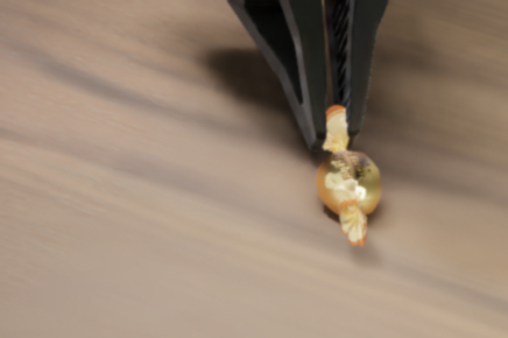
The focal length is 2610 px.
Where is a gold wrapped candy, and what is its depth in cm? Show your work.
Position in the image: (360, 195)
Edges: (318, 191), (372, 162)
Apparent size = sqrt((372 - 318)^2 + (191 - 162)^2) = 61 px
True size ≈ 2.0 cm
Depth = focal length * true size / apparent size = 2610 * 2.0 / 61 = 85.6 cm
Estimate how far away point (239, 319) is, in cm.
78.6
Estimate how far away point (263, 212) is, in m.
0.84
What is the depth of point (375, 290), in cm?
80.8
